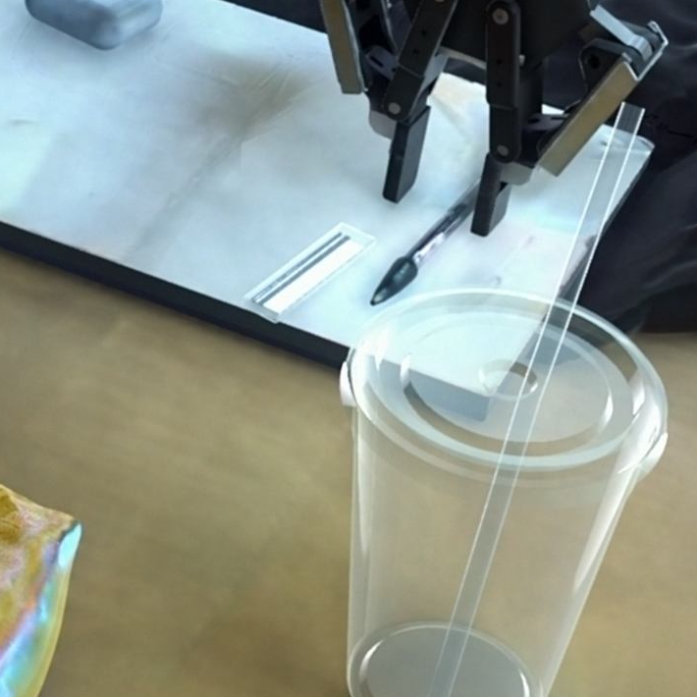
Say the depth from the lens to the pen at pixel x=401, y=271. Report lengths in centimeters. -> 90.3 centimeters
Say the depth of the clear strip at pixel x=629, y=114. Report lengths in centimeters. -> 67.4 centimeters
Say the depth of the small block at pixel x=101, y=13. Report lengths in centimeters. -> 100.7 centimeters
